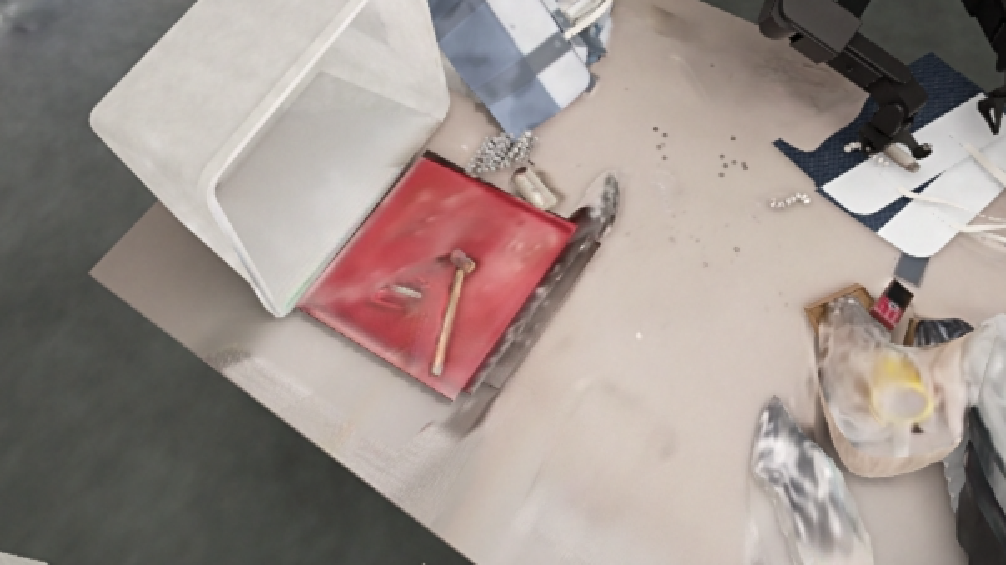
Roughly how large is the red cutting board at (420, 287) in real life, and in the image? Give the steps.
Physical size ~ 47.9 cm
Edge pixels: (374, 353), (492, 188)
Apparent size = sqrt((492 - 374)**2 + (353 - 188)**2) = 203 px
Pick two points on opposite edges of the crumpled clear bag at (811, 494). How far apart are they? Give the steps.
Physical size ~ 14.2 cm
Edge pixels: (776, 510), (844, 480)
Apparent size = sqrt((844 - 776)**2 + (510 - 480)**2) = 74 px
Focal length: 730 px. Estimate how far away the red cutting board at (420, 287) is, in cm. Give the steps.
Depth = focal length * physical size / apparent size = 730 * 47.9 / 203 = 172.3 cm
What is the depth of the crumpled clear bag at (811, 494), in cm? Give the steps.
Depth = focal length * physical size / apparent size = 730 * 14.2 / 74 = 140.1 cm
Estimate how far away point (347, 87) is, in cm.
191.7
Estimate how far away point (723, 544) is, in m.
1.399
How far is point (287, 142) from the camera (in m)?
1.858
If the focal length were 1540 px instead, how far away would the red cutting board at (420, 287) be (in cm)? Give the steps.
Depth = focal length * physical size / apparent size = 1540 * 47.9 / 203 = 363.4 cm
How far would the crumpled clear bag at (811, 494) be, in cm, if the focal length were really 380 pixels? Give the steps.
Depth = focal length * physical size / apparent size = 380 * 14.2 / 74 = 72.9 cm
